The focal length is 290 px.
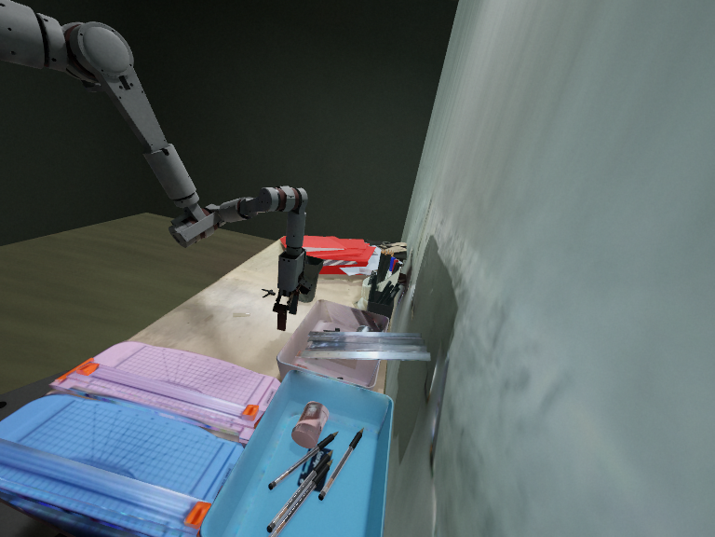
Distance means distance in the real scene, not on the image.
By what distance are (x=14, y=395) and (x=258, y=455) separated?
102.6 centimetres

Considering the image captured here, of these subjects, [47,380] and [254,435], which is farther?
[47,380]

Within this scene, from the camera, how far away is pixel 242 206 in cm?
69.1

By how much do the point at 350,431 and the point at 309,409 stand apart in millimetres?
93

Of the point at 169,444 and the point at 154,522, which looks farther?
the point at 169,444

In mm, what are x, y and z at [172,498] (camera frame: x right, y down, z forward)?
(-260, 323, 408)

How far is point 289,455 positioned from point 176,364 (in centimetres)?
32.4

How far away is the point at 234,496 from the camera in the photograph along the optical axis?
41.2cm

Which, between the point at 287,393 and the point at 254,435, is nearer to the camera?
the point at 254,435

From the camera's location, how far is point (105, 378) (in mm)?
560

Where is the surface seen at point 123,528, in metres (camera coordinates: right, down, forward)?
(-0.303, 0.335, 0.374)

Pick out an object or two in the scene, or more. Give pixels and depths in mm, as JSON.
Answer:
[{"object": "blue storage basket", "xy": [276, 454], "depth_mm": 499}, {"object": "pink cylinder", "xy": [305, 427], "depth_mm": 511}, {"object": "pink storage basket", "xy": [350, 319], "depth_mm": 883}, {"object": "pink paper trimmer", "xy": [223, 394], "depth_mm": 579}]

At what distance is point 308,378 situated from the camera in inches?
23.65

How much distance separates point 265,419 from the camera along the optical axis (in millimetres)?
500

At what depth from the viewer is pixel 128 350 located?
64.5 centimetres

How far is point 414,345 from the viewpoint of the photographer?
716 mm

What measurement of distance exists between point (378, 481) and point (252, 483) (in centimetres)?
19.7

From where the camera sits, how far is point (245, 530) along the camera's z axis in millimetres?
397
